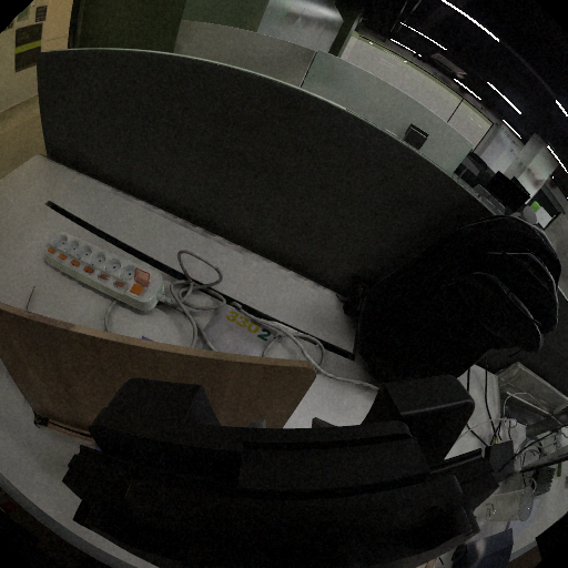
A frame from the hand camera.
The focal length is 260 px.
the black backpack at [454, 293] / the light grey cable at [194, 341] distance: 18.5 in
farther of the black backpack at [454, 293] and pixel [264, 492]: the black backpack at [454, 293]
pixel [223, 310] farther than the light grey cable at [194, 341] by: 3.9 in
